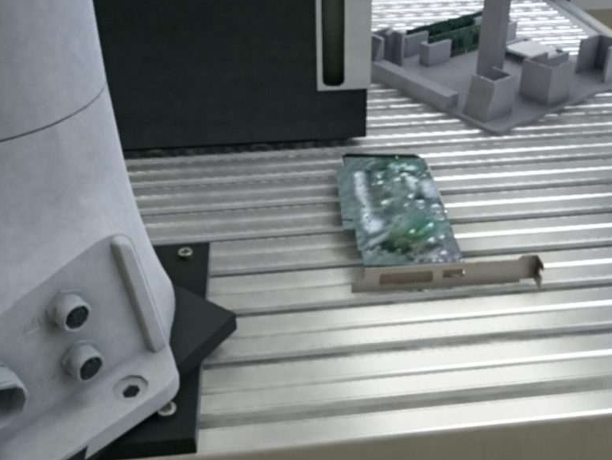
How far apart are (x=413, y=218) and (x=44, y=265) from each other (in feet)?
0.844

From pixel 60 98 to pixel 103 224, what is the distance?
0.060 meters

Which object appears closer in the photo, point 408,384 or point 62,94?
point 62,94

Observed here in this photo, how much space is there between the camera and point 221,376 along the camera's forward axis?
37.8 centimetres

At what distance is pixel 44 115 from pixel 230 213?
0.246 meters

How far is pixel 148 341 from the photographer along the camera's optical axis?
13.66 inches

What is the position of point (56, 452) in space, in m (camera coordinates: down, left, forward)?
(0.096, 0.109, 0.307)

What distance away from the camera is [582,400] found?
356 millimetres

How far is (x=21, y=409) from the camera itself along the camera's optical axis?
0.286 metres

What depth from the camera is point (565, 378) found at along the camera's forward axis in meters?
0.369

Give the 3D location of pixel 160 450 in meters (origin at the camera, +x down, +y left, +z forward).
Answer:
(0.104, 0.069, 0.334)

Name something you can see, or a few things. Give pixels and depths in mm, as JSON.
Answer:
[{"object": "grey parts holder", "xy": [527, 95], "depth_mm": 656}, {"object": "green graphics card", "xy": [410, 257], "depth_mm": 428}]

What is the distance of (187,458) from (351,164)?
0.890ft

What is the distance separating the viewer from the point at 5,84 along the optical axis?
0.842ft

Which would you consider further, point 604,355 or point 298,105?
point 298,105

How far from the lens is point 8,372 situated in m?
0.284

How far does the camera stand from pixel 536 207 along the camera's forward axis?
1.661ft

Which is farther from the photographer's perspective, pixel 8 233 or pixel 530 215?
pixel 530 215
